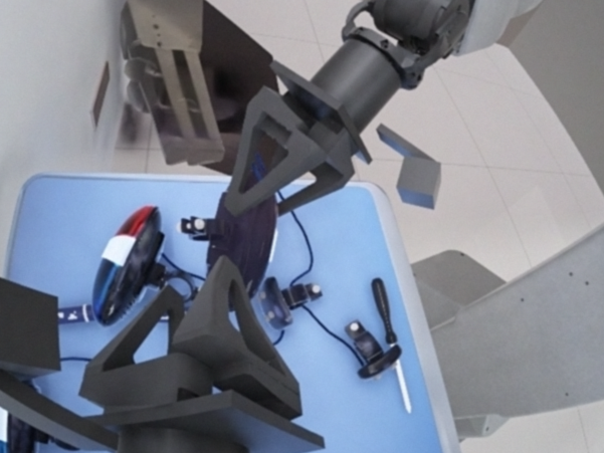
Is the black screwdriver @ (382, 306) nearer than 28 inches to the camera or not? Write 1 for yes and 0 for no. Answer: 1
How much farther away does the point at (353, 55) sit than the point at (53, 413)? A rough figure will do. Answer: 6 inches.
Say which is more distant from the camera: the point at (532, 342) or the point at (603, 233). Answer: The point at (532, 342).
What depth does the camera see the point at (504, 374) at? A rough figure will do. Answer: 16 inches.
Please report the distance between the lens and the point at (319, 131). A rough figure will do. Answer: 9 inches.
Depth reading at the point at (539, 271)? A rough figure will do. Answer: 14 inches.
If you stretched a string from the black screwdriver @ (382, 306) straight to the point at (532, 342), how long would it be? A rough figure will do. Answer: 8 inches.
